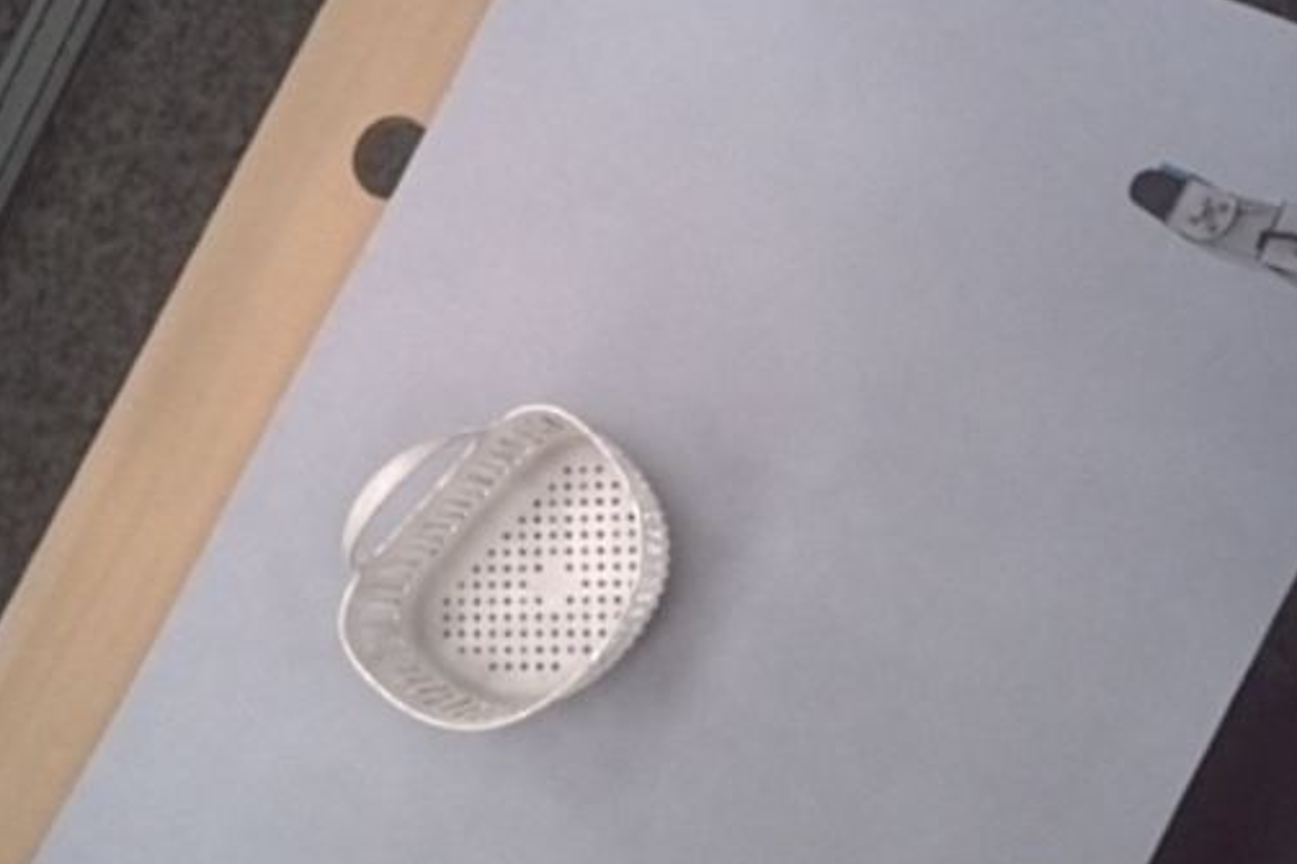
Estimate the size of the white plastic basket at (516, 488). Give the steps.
Real size ≈ 16.6 cm
Edge pixels: (343, 644), (649, 491)
Size in pixels = √((649 - 343)² + (644 - 491)²) = 342 px
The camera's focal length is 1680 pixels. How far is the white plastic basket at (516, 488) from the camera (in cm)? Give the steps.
Depth = focal length · real size / size in pixels = 1680 · 16.6 / 342 = 81.5 cm
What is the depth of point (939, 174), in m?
0.87
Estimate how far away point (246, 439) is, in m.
0.97
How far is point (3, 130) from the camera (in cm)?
178.1
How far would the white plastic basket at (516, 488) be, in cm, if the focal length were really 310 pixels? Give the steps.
Depth = focal length · real size / size in pixels = 310 · 16.6 / 342 = 15.0 cm
